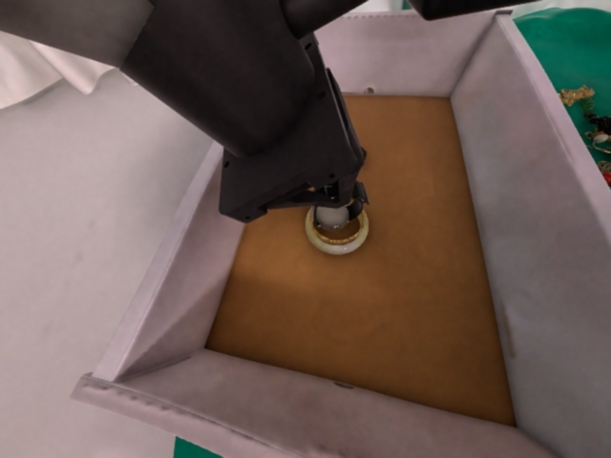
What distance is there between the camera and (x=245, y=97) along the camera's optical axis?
0.205 ft

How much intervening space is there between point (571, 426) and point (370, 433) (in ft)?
0.456

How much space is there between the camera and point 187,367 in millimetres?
148

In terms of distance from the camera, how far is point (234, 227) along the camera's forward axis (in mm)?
228

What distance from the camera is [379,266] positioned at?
219 mm

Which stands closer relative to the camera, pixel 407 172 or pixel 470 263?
pixel 470 263

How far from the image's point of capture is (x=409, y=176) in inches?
10.55

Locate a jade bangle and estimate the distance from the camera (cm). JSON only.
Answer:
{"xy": [329, 250], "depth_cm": 21.8}

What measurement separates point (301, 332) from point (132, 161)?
42.1 centimetres

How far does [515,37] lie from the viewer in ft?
0.723

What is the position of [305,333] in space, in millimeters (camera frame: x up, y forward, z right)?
(-112, 197, 1)

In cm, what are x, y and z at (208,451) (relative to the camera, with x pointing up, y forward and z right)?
(-20.5, 16.8, -8.9)

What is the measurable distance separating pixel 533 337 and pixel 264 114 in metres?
0.260

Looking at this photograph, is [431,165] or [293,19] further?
[431,165]

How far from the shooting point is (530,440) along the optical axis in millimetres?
140

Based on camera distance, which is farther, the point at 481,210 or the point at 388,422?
the point at 481,210

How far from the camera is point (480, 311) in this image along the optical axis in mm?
192

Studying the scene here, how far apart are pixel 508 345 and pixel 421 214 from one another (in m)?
0.152

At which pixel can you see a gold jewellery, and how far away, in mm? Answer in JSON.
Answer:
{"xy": [571, 97], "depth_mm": 306}
